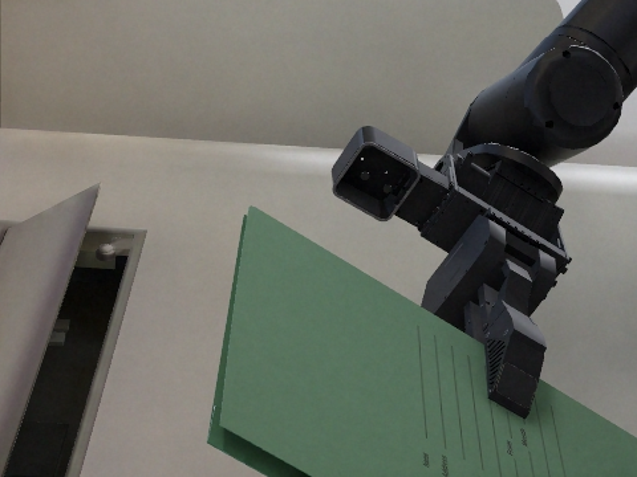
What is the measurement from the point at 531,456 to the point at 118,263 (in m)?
0.77

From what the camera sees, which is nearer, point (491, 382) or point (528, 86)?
point (491, 382)

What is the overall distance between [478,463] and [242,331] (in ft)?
0.50

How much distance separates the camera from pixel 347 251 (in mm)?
1672

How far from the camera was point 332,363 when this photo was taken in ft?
3.38

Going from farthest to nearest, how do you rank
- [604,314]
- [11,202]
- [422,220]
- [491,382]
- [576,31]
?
[11,202]
[604,314]
[576,31]
[422,220]
[491,382]

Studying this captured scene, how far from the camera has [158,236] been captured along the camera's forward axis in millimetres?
1679

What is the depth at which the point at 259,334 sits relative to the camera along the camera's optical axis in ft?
3.31

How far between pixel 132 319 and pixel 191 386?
0.11 meters

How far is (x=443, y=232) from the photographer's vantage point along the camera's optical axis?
4.202ft

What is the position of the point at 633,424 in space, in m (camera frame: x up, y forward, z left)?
(-0.143, 1.438, -0.242)

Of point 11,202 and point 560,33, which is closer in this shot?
point 560,33

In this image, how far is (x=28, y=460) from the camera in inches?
59.06

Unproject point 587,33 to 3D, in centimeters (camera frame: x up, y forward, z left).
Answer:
(15.0, 136.5, -19.6)

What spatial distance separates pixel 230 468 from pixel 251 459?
17.56 inches

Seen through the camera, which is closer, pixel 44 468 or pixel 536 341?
pixel 536 341

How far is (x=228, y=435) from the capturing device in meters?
0.92

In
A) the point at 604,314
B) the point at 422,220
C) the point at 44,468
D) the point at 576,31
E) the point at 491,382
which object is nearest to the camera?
the point at 491,382

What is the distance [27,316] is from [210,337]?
0.15m

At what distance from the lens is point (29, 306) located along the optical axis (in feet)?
4.85

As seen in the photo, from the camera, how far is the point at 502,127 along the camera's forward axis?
136.6 centimetres

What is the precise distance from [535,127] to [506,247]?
127 mm

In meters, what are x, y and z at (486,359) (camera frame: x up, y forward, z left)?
(-0.075, 1.151, -0.103)
